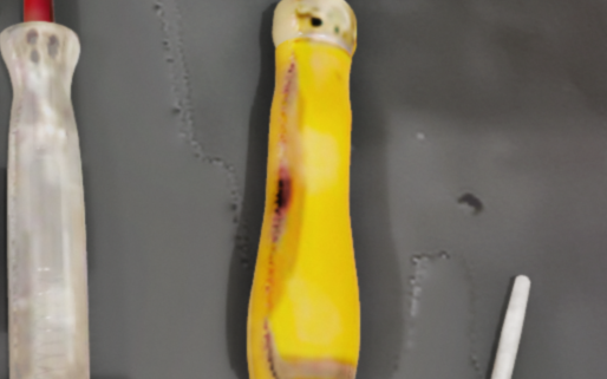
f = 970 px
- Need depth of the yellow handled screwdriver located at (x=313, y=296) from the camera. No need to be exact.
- 16 centimeters.
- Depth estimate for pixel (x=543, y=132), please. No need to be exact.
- 20 centimeters.
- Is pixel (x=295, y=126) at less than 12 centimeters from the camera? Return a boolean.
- False
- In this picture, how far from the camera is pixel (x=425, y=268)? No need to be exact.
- 19 centimeters.
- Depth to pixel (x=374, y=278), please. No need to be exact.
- 19 centimeters.
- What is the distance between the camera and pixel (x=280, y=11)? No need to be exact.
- 19 centimeters.
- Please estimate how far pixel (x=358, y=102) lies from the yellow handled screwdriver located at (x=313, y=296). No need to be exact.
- 5 centimeters.
